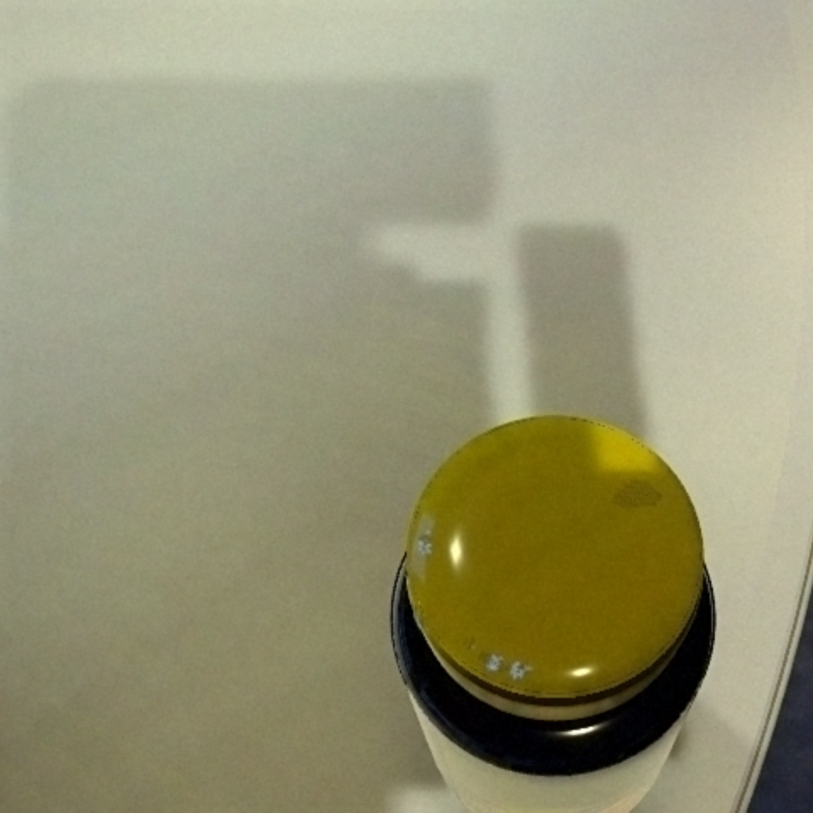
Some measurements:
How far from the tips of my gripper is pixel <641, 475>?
Roughly 0.087 m.
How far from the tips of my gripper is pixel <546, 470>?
Roughly 0.086 m.
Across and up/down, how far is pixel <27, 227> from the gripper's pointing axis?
0.127 m to the left, 0.015 m down.
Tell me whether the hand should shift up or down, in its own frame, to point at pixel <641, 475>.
Down.
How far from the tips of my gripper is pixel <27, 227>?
Roughly 0.271 m.
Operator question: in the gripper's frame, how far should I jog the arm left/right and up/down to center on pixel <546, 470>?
0.002 m to the right, 0.022 m down.
